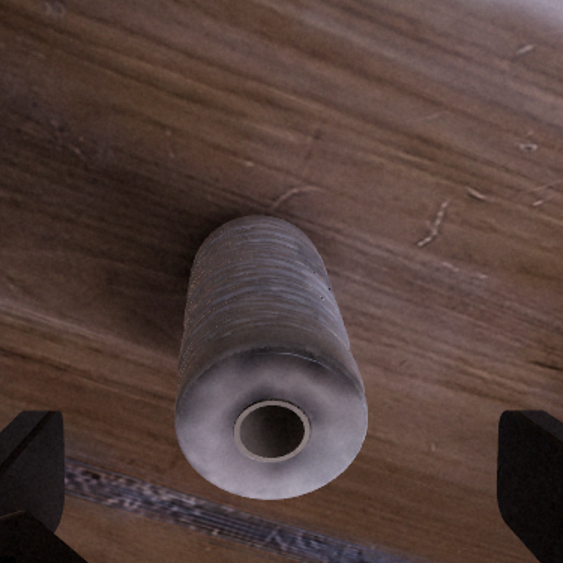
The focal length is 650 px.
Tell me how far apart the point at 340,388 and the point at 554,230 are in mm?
141

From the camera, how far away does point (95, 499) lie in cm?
30.7

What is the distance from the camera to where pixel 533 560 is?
343mm

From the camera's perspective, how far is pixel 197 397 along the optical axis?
6.54 inches

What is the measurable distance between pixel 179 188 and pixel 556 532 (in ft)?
0.57

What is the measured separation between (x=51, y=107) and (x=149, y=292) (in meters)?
0.08

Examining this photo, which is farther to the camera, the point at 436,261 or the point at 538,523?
the point at 436,261

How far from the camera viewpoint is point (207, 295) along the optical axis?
0.20 m

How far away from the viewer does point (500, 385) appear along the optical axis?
0.29 meters

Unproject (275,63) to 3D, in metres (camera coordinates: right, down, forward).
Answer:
(-0.003, -0.077, 0.226)

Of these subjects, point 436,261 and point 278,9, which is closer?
point 278,9

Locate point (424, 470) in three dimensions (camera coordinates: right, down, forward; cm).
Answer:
(6.5, 8.8, 31.3)

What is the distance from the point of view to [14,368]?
0.27m

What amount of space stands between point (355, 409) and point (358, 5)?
0.14 metres

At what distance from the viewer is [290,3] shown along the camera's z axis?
21.8 cm

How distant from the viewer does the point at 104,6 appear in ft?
0.70
